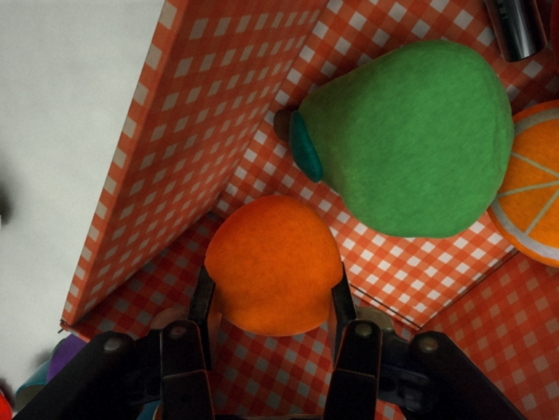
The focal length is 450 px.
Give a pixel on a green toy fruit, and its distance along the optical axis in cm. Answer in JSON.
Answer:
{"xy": [422, 140], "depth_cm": 12.9}

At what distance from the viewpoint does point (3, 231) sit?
31.2 centimetres

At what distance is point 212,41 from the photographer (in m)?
0.117

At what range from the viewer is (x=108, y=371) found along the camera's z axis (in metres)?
0.123

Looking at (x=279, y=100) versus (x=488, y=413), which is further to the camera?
(x=279, y=100)

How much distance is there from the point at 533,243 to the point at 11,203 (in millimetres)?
299

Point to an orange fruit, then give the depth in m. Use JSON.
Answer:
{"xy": [259, 287], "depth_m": 0.154}

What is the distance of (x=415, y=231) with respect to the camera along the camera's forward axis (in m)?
0.146

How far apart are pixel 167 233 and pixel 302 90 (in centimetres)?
8.5

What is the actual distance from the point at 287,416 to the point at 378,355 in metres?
0.031

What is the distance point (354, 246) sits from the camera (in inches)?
8.70

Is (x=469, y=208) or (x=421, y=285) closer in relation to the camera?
(x=469, y=208)

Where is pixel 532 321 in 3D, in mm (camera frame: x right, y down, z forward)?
(101, 44, 179)

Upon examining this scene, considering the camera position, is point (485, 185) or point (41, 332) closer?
point (485, 185)

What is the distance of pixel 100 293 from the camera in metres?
0.176

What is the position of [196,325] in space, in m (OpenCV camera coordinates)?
(-0.026, 0.036, 0.139)

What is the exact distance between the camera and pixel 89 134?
24.8 cm

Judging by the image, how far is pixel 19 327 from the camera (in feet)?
1.213

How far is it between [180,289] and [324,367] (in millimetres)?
75

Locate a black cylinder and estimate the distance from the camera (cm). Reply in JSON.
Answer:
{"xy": [516, 39], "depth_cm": 15.1}
